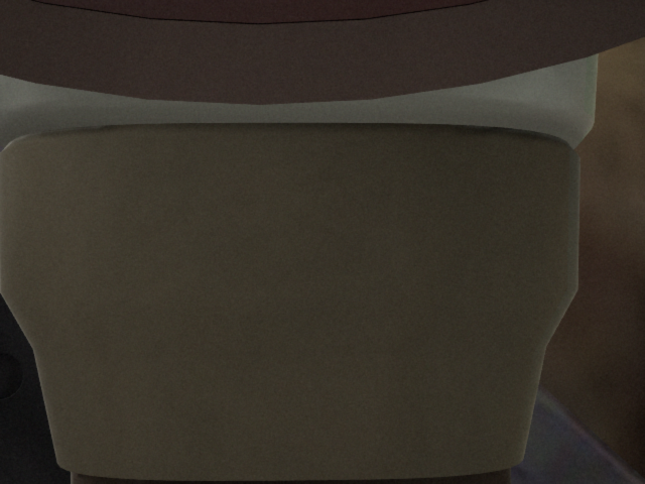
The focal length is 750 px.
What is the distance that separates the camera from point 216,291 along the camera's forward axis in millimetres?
68

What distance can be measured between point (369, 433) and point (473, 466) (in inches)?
0.44

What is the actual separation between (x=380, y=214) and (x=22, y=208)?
0.034 m

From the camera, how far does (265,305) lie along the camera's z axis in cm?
6.9

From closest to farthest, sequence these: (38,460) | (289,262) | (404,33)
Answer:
(404,33), (289,262), (38,460)

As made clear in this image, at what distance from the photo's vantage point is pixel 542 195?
0.072 metres

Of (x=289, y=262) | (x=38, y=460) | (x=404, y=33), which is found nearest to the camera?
(x=404, y=33)

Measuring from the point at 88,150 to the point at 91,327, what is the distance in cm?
1.6

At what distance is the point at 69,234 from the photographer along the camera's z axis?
0.229ft

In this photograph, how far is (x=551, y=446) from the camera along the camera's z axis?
0.673 feet

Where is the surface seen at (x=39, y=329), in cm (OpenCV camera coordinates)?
(-2.8, 0.9, 7.3)

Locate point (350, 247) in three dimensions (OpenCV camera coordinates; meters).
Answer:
(0.003, 0.001, 0.068)

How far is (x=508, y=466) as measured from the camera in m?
0.076

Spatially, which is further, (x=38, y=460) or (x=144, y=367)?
(x=38, y=460)

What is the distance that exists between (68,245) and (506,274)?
0.135ft

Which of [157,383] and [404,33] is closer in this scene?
[404,33]

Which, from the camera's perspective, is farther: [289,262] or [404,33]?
[289,262]

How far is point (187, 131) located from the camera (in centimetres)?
6.9

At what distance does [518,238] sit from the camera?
0.233 ft

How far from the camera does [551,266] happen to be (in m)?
0.073

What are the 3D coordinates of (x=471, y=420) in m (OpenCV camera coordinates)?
(0.014, 0.017, 0.072)

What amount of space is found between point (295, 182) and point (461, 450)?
0.030 meters

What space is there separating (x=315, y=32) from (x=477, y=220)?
0.043 meters
